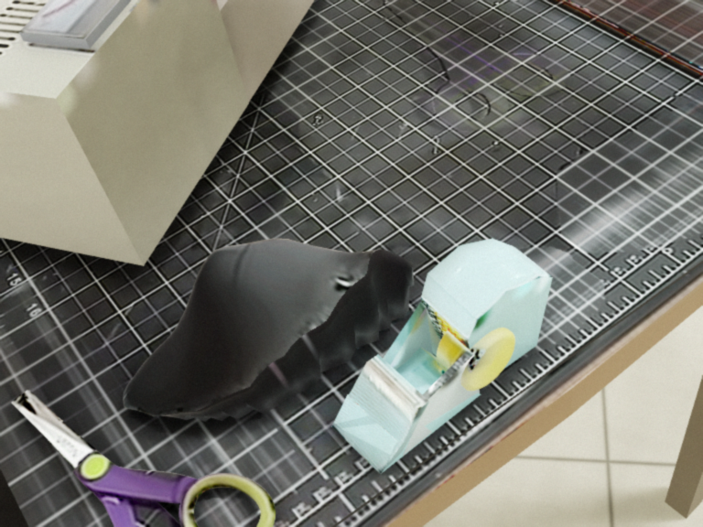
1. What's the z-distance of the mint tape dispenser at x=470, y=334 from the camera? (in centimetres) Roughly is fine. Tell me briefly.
Somewhere near 31cm.
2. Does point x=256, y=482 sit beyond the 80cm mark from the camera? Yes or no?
No.
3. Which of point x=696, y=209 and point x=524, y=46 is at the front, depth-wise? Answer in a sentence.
Point x=696, y=209 is the nearer one.
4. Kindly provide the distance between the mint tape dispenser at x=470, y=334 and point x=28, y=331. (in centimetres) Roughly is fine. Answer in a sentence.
It comes to 21cm.
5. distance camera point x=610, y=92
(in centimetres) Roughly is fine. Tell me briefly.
About 45cm from the camera.
